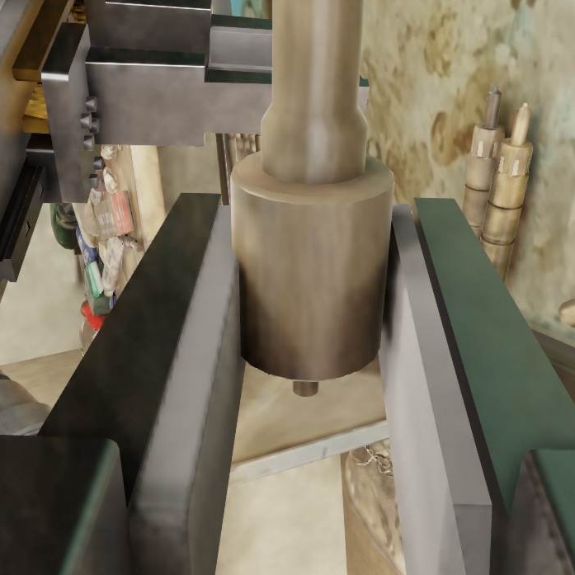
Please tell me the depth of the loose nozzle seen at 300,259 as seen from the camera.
60 mm
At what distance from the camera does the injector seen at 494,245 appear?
394 mm
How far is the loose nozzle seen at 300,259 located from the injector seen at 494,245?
351 mm
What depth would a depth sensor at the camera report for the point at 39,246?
1101 mm
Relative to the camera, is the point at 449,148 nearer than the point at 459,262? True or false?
false
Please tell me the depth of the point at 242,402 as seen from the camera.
939 mm
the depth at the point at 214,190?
1192 mm
